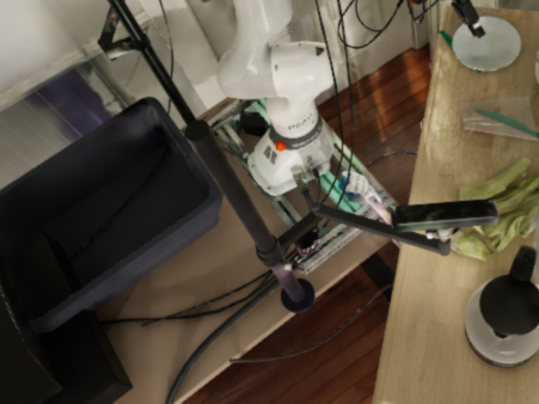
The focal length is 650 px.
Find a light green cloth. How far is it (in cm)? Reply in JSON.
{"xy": [504, 232], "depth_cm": 137.7}
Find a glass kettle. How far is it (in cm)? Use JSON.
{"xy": [515, 307], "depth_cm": 115.8}
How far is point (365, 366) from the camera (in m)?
2.21
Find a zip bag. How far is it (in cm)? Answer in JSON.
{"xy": [504, 118], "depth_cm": 158.7}
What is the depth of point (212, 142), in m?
0.90
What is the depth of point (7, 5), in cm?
167.0
